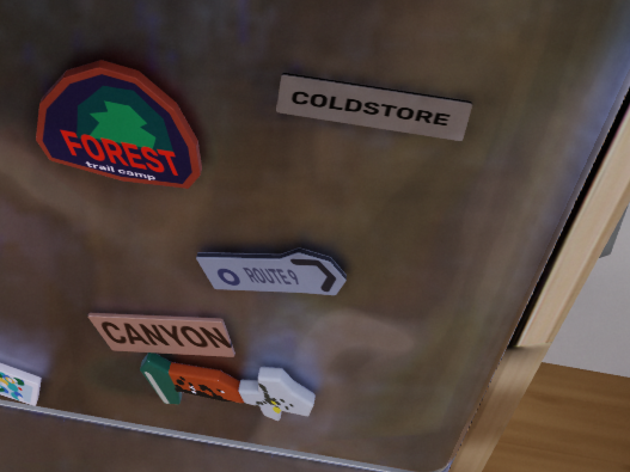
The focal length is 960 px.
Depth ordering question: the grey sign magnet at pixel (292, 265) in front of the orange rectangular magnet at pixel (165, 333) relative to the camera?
Yes.
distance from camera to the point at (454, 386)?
Somewhere near 59.2 centimeters.
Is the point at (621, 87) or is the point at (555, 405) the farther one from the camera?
That would be the point at (555, 405).
